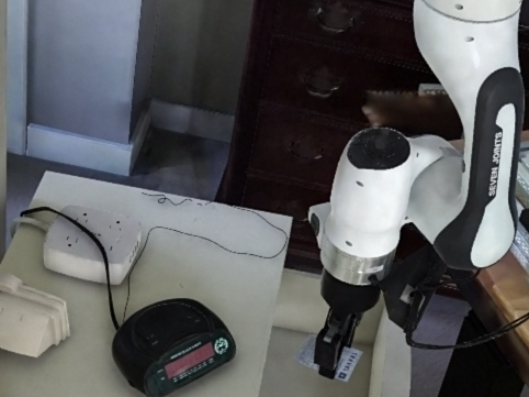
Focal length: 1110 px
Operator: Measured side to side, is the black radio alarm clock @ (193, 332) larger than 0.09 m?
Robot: Yes
